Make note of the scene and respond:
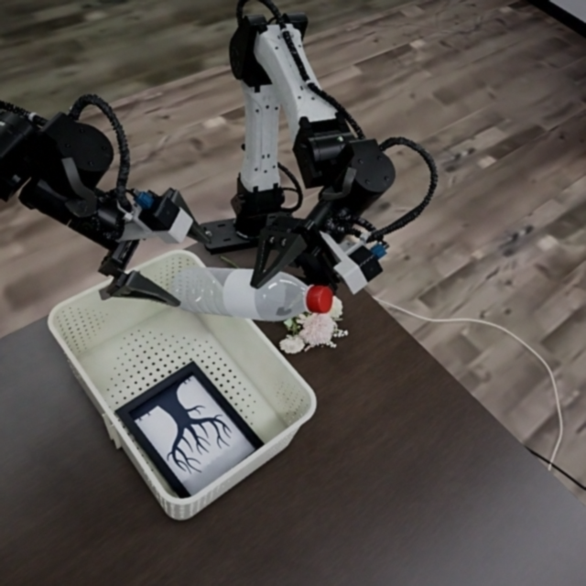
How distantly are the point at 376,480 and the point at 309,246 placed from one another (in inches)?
17.40

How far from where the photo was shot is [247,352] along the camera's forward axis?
3.150ft

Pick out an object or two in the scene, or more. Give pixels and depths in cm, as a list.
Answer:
- clear bottle (206, 282): 74.2 cm
- white plastic basket (254, 373): 97.7 cm

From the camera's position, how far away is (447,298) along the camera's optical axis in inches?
86.01

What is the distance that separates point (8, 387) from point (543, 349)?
1802mm

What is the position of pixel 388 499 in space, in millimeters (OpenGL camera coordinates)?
(153, -330, -930)

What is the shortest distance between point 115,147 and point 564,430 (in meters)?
1.988

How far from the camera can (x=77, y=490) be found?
2.836ft

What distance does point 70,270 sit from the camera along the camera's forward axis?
2002 mm

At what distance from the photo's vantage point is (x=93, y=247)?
207.3 centimetres

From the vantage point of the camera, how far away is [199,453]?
35.91 inches

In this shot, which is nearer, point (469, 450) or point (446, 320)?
point (469, 450)

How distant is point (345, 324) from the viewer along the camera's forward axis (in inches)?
44.02

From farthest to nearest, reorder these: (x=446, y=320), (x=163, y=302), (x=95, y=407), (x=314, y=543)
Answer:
(x=446, y=320) > (x=95, y=407) > (x=314, y=543) > (x=163, y=302)

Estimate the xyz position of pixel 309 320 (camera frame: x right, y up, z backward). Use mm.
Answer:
(30, -50, -1033)

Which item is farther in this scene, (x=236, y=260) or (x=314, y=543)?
(x=236, y=260)

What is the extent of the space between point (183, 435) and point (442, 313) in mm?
1420

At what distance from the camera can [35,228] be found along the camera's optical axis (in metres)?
2.084
